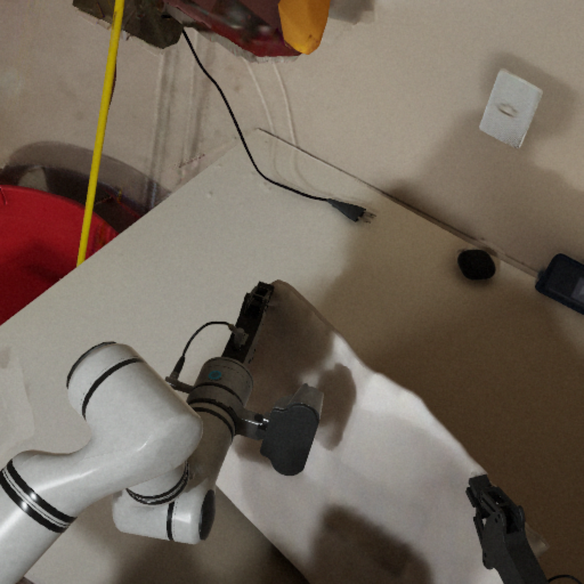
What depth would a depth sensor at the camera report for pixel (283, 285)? about 5.2 ft
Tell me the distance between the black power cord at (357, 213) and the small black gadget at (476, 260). about 0.7 ft
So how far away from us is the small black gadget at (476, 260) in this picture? about 7.2 ft
